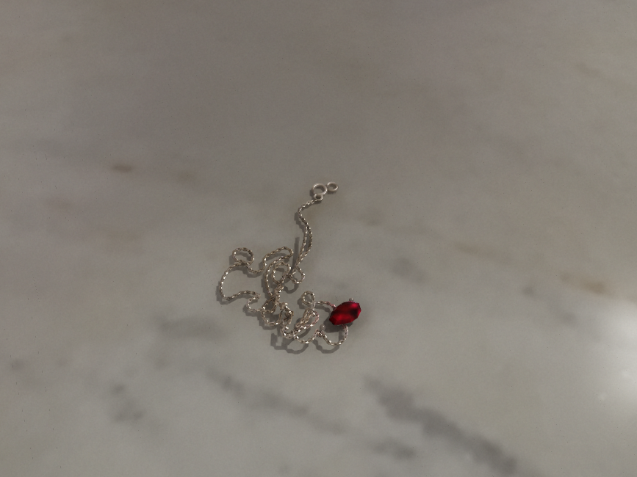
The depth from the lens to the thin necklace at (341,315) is 0.14 m.
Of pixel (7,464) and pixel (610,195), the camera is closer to pixel (7,464).
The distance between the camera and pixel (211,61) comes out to 0.20 m.
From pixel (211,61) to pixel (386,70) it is 0.07 m.
